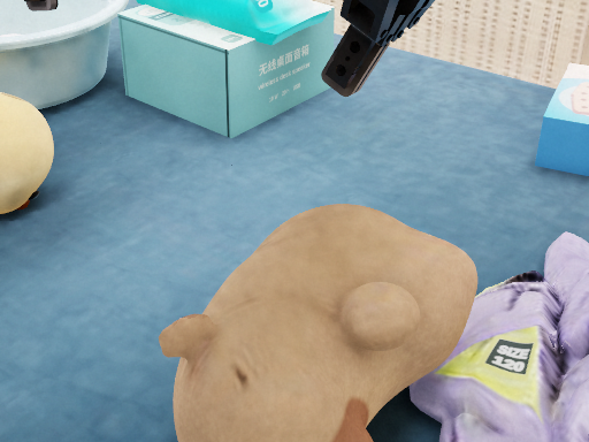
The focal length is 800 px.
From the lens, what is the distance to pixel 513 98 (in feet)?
2.880

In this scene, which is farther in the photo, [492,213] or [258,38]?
[258,38]

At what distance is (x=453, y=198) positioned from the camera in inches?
27.75

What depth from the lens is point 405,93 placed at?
2.917ft

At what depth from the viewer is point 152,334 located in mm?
557

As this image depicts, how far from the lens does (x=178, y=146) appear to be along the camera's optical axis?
78.7 centimetres

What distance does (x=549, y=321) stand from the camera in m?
0.511

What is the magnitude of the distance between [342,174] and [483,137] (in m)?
0.162

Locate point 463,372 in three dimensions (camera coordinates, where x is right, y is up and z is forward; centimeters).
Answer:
(10.0, -9.0, 47.6)

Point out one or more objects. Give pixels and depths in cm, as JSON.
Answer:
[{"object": "brown plush toy", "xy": [242, 367], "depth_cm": 36.9}]

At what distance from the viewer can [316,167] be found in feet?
2.467

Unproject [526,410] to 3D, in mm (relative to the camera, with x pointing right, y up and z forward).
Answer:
(132, -108, 456)

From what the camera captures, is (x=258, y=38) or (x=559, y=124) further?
(x=258, y=38)

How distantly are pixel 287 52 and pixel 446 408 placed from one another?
17.86 inches

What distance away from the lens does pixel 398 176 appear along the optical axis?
0.737 m

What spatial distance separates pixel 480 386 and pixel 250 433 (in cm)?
16.5

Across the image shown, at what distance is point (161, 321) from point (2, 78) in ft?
1.259

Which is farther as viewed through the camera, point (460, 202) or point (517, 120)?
point (517, 120)
